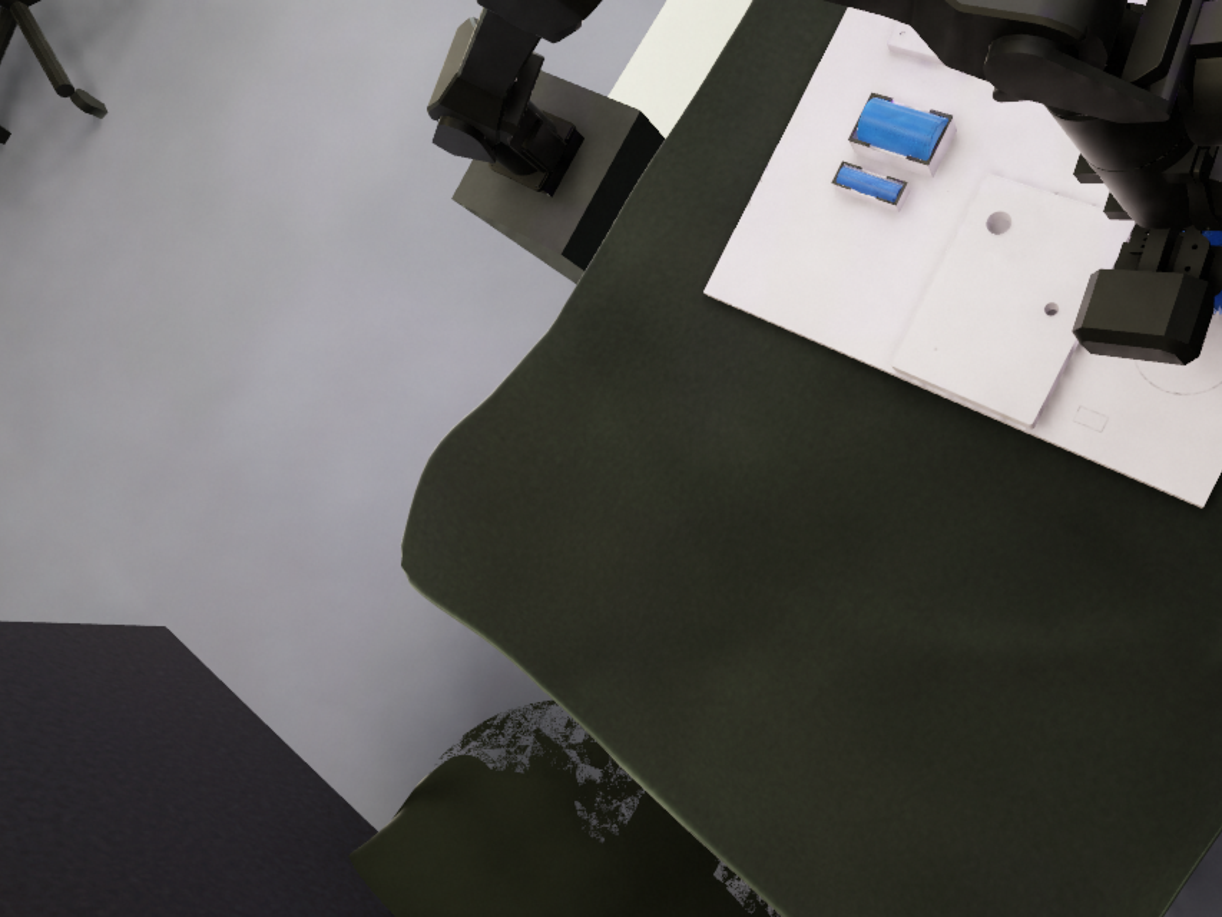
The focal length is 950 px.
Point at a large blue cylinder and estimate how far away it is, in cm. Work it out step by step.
Position in the image: (877, 122)
Edge pixels: (859, 118), (936, 140)
Apparent size = √((936 − 859)² + (140 − 118)²) = 80 px
Actual size ≈ 6.0 cm
Distance = focal length × actual size ÷ apparent size = 950 × 6.0 ÷ 80 = 71.2 cm
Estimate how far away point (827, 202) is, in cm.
72.0
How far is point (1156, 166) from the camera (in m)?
0.45
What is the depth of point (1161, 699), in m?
0.58
